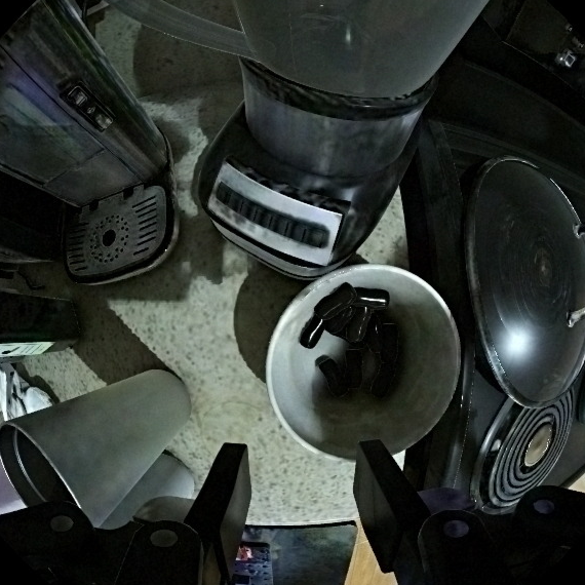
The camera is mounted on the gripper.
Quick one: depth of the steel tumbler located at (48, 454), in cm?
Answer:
6.8 centimeters
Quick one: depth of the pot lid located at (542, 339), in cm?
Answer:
17.2 centimeters
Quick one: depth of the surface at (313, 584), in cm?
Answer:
28.9 centimeters
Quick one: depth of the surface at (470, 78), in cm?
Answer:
14.3 centimeters
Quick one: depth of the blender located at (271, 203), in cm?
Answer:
17.3 centimeters
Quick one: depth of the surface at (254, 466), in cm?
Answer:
24.9 centimeters
